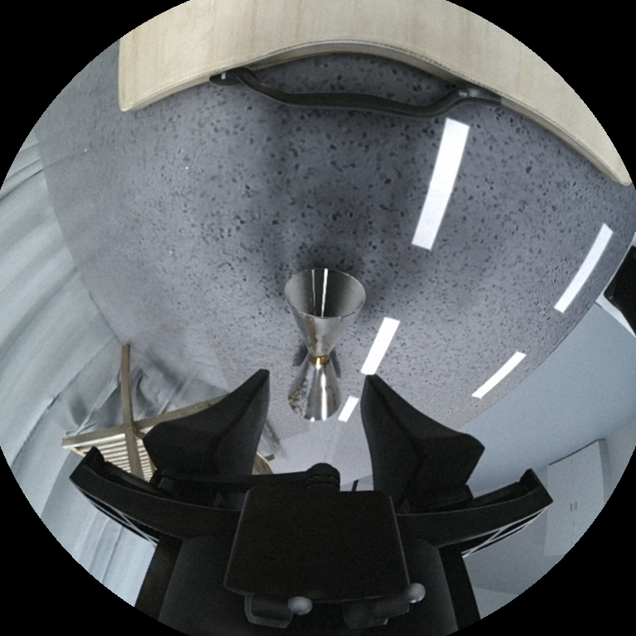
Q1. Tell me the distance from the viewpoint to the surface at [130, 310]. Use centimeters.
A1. Around 26.8 centimeters

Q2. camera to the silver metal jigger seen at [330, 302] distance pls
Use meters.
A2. Around 0.142 meters

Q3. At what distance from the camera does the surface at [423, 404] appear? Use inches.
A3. Around 8.1 inches

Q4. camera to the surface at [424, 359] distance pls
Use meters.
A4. Around 0.163 meters

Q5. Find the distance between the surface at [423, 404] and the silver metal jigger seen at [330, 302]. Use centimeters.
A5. Around 14.9 centimeters

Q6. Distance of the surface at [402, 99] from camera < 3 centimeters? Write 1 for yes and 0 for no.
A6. 0

